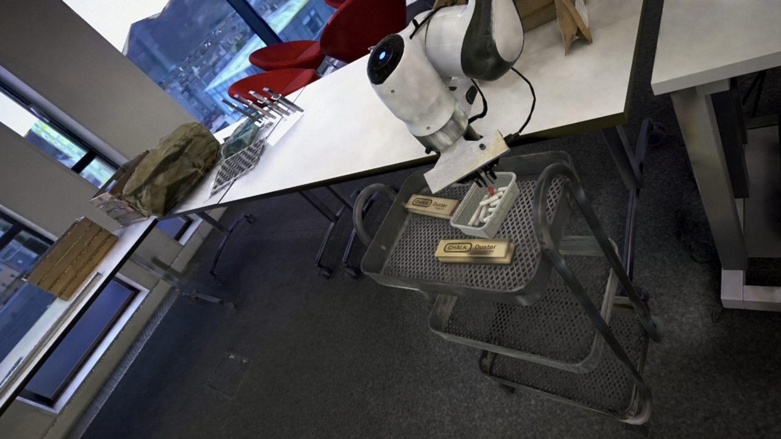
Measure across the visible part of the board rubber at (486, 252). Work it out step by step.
Real span: about 15.3 cm
Opposite edges: (435, 252), (515, 252)
Apparent span = 515 - 435 = 80 px
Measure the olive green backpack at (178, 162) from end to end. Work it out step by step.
Real span: about 49.9 cm
Opposite edges: (138, 209), (208, 128)
Apparent span = sqrt((208 - 138)^2 + (209 - 128)^2) = 107 px
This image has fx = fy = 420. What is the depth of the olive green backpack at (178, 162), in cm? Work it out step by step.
Depth = focal length * real span / apparent span = 420 * 49.9 / 107 = 195.9 cm
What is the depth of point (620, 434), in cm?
101.9
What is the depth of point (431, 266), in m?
0.830
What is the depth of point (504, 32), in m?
0.529
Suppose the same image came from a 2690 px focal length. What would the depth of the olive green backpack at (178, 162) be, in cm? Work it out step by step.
Depth = focal length * real span / apparent span = 2690 * 49.9 / 107 = 1254.5 cm
